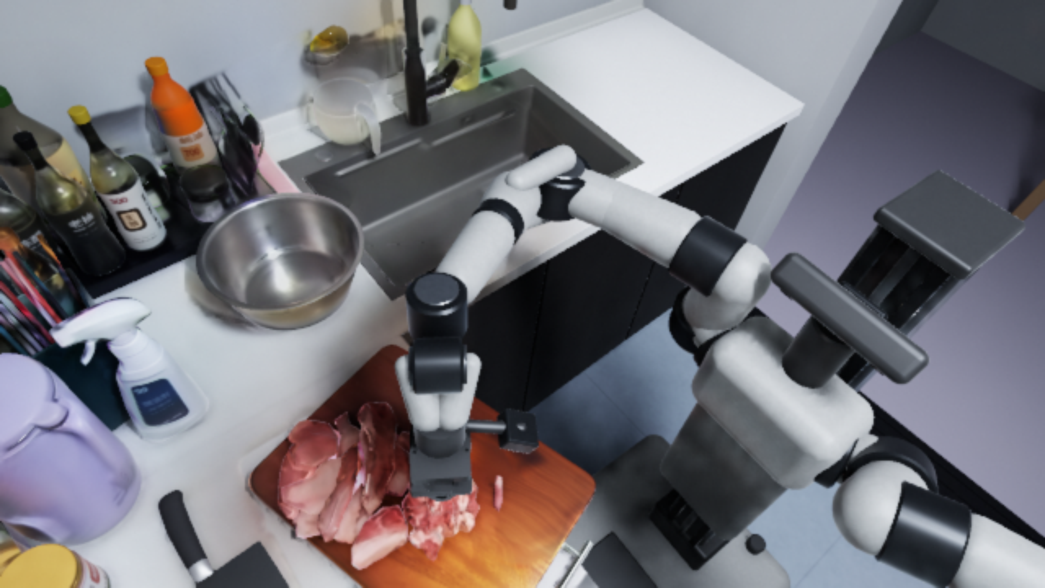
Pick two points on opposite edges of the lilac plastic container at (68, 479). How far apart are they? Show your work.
True size ≈ 15.7 cm
Opposite edges: (38, 540), (99, 420)
Apparent size = √((99 − 38)² + (540 − 420)²) = 135 px
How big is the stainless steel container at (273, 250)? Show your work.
True size ≈ 25.1 cm
Opposite edges: (207, 230), (350, 282)
Apparent size = √((350 − 207)² + (282 − 230)²) = 152 px
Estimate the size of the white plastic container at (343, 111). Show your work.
True size ≈ 13.9 cm
Opposite edges: (346, 78), (346, 145)
Apparent size = 145 − 78 = 67 px
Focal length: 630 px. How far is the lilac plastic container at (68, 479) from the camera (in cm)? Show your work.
Depth = focal length × true size / apparent size = 630 × 15.7 / 135 = 73.3 cm
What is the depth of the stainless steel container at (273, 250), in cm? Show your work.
Depth = focal length × true size / apparent size = 630 × 25.1 / 152 = 104.0 cm
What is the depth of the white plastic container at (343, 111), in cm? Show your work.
Depth = focal length × true size / apparent size = 630 × 13.9 / 67 = 130.7 cm
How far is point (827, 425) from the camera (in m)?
0.731
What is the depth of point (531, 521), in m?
0.846
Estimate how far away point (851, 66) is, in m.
1.502
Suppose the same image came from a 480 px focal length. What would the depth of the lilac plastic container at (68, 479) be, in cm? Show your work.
Depth = focal length × true size / apparent size = 480 × 15.7 / 135 = 55.8 cm
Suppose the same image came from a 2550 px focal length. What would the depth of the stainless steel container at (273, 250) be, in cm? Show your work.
Depth = focal length × true size / apparent size = 2550 × 25.1 / 152 = 421.1 cm
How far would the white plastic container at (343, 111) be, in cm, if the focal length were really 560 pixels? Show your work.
Depth = focal length × true size / apparent size = 560 × 13.9 / 67 = 116.2 cm
